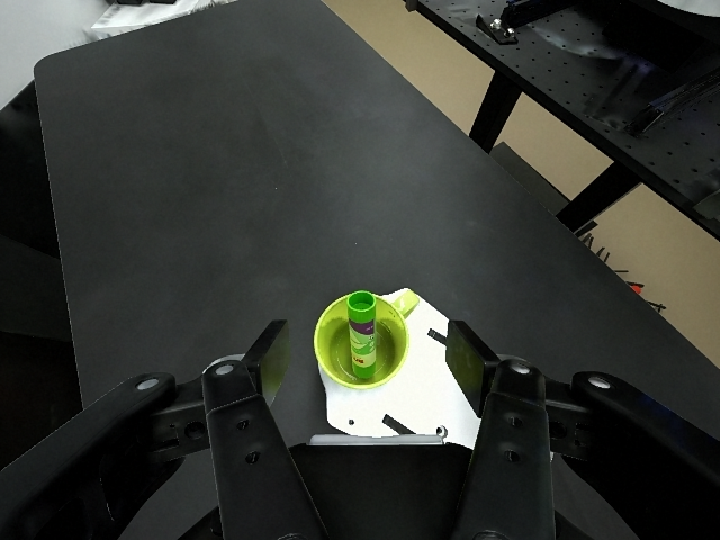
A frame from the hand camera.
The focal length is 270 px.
Input: I'd like to know the distance between the spot at column 547, row 231 and the green glue stick seen at column 359, row 335.
Output: Estimated: 35.5 centimetres.
Input: Tell me the distance from the camera to the spot at column 288, row 109.
Output: About 54.2 centimetres from the camera.
Input: What distance separates the spot at column 234, row 222 from the spot at column 154, row 128?
Output: roughly 29.3 centimetres
Input: How far are the spot at column 588, row 280 and the spot at column 288, row 109 from each other?
Output: Best guess: 59.7 centimetres.
Input: What is the depth value of the green glue stick seen at column 359, row 335?
Output: That's 25.3 centimetres.
Input: Give an estimate of the distance between the spot at column 167, row 212 and the spot at column 673, row 135.
Output: Just about 73.8 centimetres.
Input: Which of these two is further from the camera: the spot at column 167, row 212, the spot at column 588, row 280?
Output: I'd go with the spot at column 167, row 212.
